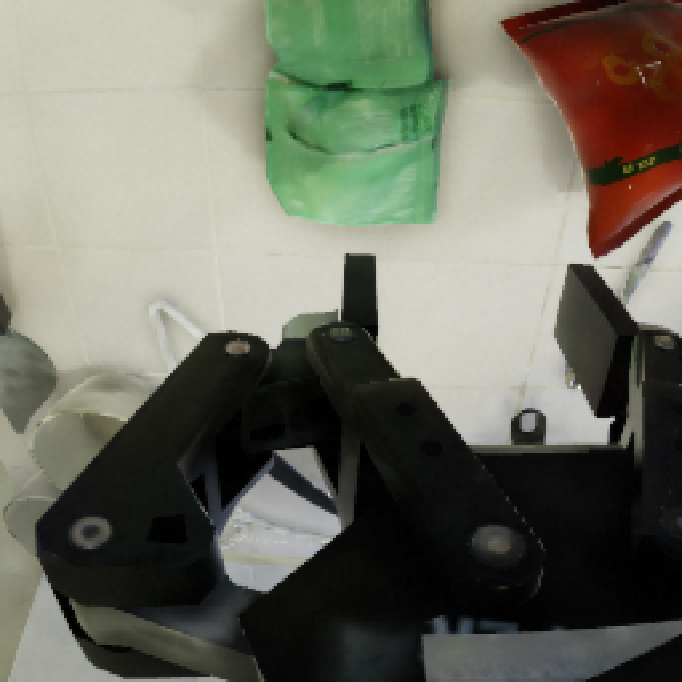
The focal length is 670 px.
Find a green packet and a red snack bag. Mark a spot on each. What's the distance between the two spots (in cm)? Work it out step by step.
Green packet: at (326, 102), depth ≈ 34.8 cm
Red snack bag: at (643, 83), depth ≈ 28.8 cm
Gap across the image ≈ 15.2 cm
Depth gap = 34.8 − 28.8 = 6.0 cm
Distance = √(gap across the image² + depth gap²) = √(15.2² + 6.0²) = 16.3 cm
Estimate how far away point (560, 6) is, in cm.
31.7
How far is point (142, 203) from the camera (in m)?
0.406
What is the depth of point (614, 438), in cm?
13.0
